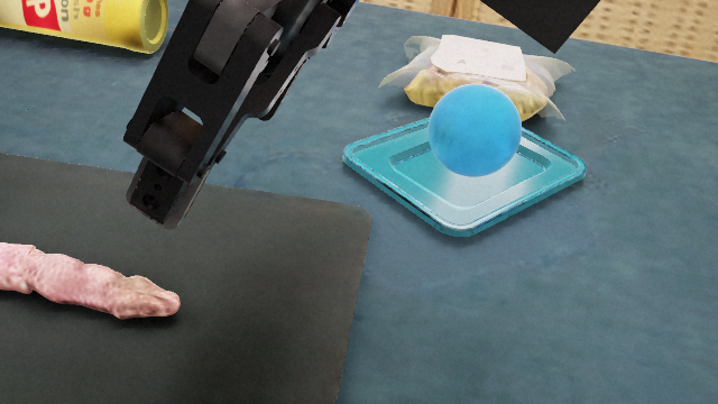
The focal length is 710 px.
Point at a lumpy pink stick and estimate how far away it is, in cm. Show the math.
Position in the image: (57, 284)
Opposite edges: (18, 266), (177, 311)
Apparent span = √((177 - 18)² + (311 - 266)²) = 165 px
Real span ≈ 8.2 cm
Depth = focal length · real span / apparent span = 710 · 8.2 / 165 = 35.3 cm
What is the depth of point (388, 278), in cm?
39.8
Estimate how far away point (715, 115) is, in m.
0.621
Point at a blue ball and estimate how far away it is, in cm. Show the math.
Position in the image: (486, 138)
Opposite edges: (427, 130), (521, 130)
Apparent span = 521 - 427 = 94 px
Real span ≈ 6.1 cm
Depth = focal length · real span / apparent span = 710 · 6.1 / 94 = 46.1 cm
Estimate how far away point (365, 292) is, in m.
0.387
